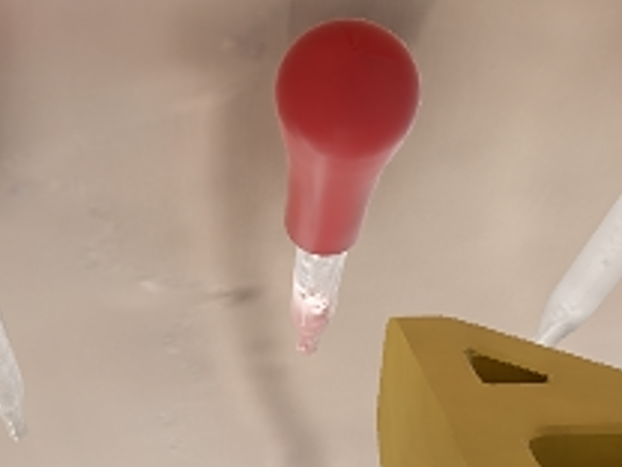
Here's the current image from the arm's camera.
From where the camera sits, does the spot at pixel 100,127 lie nearer than the spot at pixel 225,303? Answer yes or no. yes
From the camera's viewpoint, is the red rubber bulb seen at 327,76 closer in than the spot at pixel 405,339? Answer yes or no. no
distance camera the spot at pixel 426,348 86 mm
So how far away from us is the spot at pixel 575,31 in this picture? 138 mm
From this vantage point, how far off is the spot at pixel 506,40? 138 mm
depth from camera for the spot at pixel 195,49 128 mm
